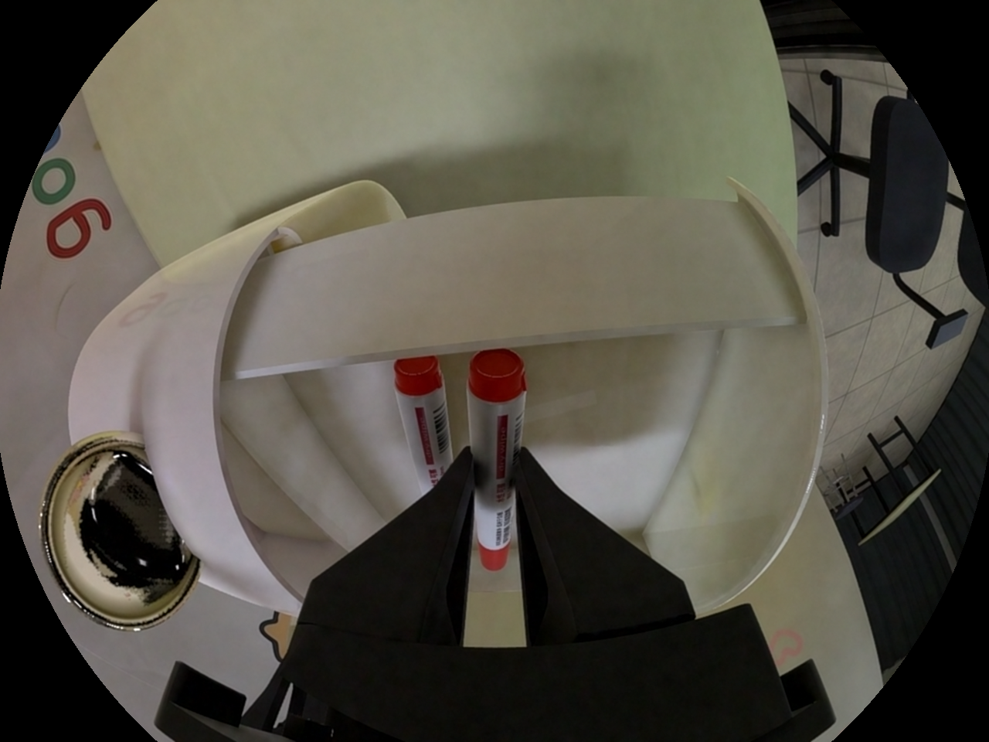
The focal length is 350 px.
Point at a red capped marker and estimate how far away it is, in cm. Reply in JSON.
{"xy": [489, 403], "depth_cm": 8.3}
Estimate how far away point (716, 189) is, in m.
0.203
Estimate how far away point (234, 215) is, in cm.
21.3
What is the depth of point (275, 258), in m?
0.085
